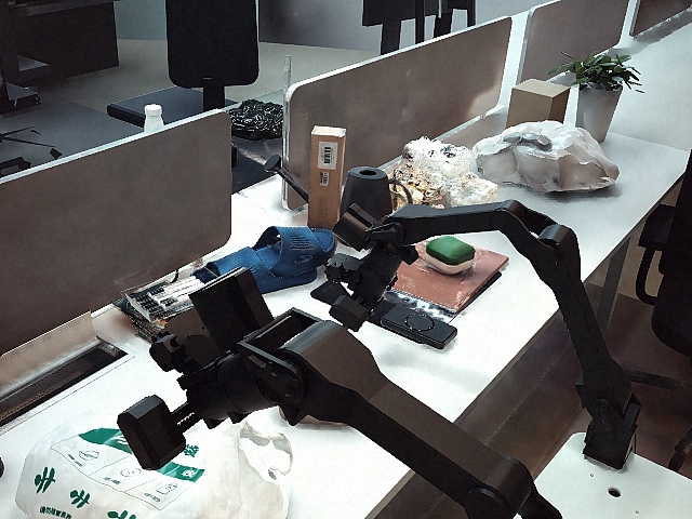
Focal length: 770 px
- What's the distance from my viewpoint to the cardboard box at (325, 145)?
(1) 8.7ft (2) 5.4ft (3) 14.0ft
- (2) 5.4ft
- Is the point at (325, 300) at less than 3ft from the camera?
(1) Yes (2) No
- (2) No
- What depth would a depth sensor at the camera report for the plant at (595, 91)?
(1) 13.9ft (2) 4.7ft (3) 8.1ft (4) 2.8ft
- (3) 8.1ft
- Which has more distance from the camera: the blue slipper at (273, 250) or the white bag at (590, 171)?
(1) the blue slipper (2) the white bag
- (2) the white bag
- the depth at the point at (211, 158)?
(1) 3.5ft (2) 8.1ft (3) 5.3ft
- (3) 5.3ft
